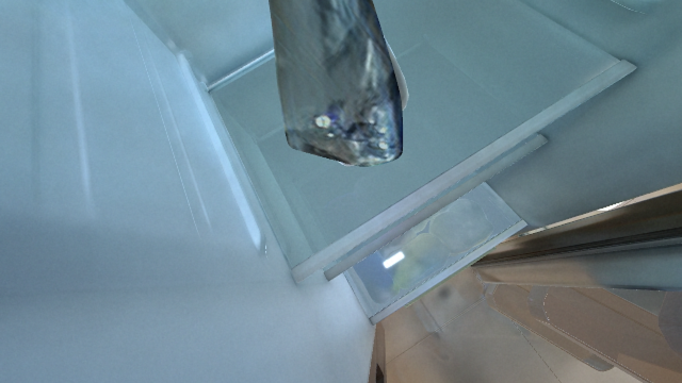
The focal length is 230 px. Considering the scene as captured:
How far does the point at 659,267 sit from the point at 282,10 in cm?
59.4

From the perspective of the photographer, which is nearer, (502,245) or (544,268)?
(544,268)

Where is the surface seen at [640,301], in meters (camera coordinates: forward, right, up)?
(0.538, 0.692, -0.254)

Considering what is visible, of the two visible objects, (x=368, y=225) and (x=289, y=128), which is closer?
(x=289, y=128)

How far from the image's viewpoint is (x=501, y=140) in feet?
0.84

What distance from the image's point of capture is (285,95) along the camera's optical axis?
14.5 centimetres

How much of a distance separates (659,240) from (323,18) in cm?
53.8

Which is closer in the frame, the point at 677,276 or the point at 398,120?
the point at 398,120

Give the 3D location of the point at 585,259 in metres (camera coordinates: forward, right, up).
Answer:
(0.481, 0.505, -0.140)

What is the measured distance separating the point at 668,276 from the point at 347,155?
520 millimetres

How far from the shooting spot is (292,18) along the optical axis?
0.13 m

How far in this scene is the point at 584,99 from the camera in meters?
0.26

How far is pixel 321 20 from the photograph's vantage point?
13.3 centimetres

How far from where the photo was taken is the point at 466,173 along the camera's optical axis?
0.822ft

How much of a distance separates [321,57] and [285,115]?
0.04 metres

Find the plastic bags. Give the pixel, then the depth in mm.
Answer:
(339, 70), 140 mm

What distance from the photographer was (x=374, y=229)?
24.7 centimetres

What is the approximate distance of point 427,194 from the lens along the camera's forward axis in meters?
0.25
